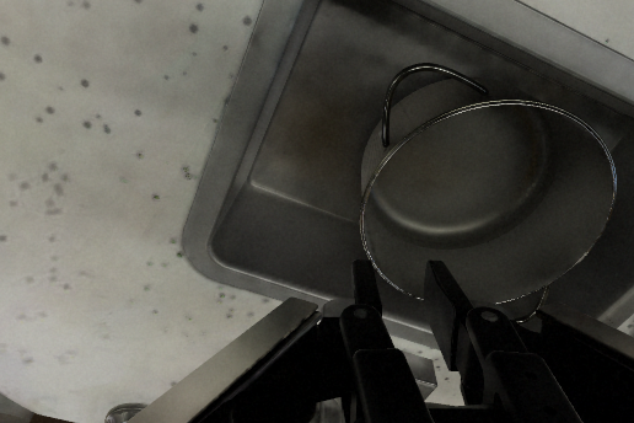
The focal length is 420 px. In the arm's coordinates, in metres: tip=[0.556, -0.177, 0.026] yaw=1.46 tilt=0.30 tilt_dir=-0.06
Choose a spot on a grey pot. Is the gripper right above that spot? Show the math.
Grey pot: pixel (528, 178)
Going straight down, the gripper lands at: (368, 153)
Gap right in the picture ≈ 0.107 m
Gap up in the picture ≈ -0.019 m
Picture right, in the arm's axes = (cos(yaw), sin(yaw)) = (cos(1.46), sin(1.46)) = (0.111, 0.994)
Picture up, in the arm's axes = (-sin(yaw), cos(yaw)) = (-0.994, 0.111)
Move = gap right × picture right + gap up × picture up = 0.107 × (0.111, 0.994) + (-0.019) × (-0.994, 0.111) = (0.031, 0.104) m
New position = tip + move = (0.556, -0.177) + (0.031, 0.104) = (0.587, -0.073) m
Distance to move = √(0.031² + 0.104²) = 0.109 m
Lined up (within 0.02 m)? 0.109 ≥ 0.02, so no
